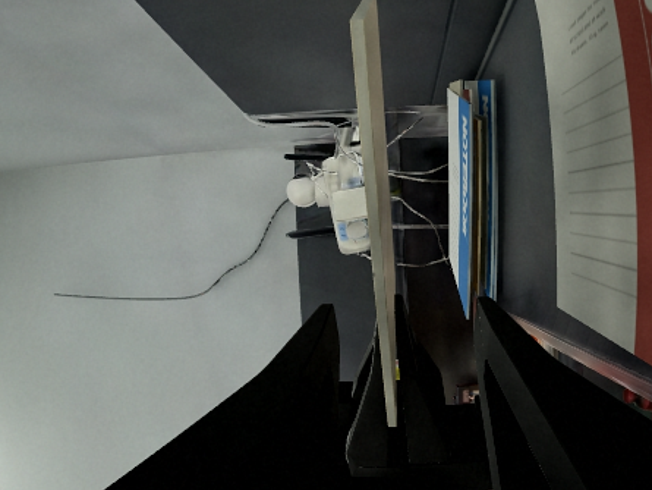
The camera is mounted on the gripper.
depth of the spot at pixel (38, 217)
1.331m from the camera.
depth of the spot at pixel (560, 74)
0.228m from the camera.
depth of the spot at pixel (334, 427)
0.103m from the camera.
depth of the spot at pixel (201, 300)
1.239m from the camera.
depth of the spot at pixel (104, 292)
1.285m from the camera.
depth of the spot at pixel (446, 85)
0.636m from the camera.
